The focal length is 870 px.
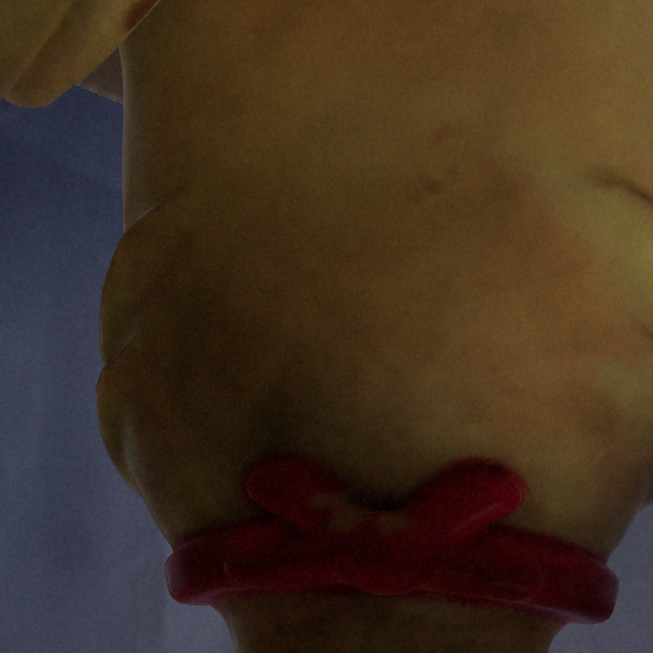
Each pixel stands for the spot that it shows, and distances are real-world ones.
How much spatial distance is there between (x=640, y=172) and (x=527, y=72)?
0.016 metres

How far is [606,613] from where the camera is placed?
89 mm

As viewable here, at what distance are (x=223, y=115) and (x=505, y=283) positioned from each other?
0.038 m

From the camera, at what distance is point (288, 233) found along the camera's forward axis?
0.296ft

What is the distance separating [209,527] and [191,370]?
1.6cm

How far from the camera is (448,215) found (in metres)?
0.088

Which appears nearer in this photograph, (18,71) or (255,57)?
(18,71)

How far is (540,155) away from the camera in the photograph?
9.0 centimetres

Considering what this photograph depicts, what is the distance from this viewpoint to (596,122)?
9.2 cm

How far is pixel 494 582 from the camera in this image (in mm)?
78

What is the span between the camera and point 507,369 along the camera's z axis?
8.3 centimetres

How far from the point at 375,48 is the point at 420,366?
0.120ft

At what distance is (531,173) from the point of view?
8.9cm

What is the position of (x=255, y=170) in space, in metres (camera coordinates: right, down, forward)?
(-0.008, -0.017, 0.095)

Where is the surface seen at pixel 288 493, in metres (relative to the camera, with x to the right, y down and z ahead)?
(-0.004, 0.016, 0.080)

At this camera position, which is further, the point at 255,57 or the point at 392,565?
the point at 255,57

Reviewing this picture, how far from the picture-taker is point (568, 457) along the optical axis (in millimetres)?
84

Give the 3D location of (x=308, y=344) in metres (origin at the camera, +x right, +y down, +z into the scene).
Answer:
(-0.002, 0.002, 0.085)
